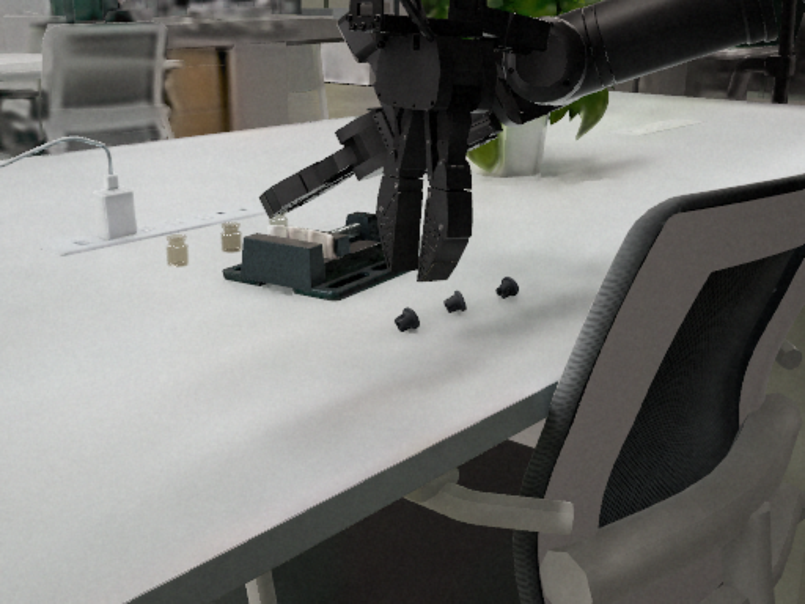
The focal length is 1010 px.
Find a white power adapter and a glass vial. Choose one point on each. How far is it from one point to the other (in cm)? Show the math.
White power adapter: pixel (115, 202), depth ≈ 108.2 cm
Glass vial: pixel (178, 252), depth ≈ 98.9 cm
Offset across the image ≈ 10.5 cm
Depth offset = 108.2 - 98.9 = 9.3 cm
Distance = √(offset across the image² + depth offset²) = √(10.5² + 9.3²) = 14.0 cm
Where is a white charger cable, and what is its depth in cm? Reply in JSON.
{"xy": [110, 180], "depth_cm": 108.2}
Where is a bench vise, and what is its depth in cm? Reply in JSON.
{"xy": [360, 265], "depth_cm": 95.8}
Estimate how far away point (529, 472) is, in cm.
73.5
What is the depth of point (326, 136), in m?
1.905
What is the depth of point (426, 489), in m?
0.704
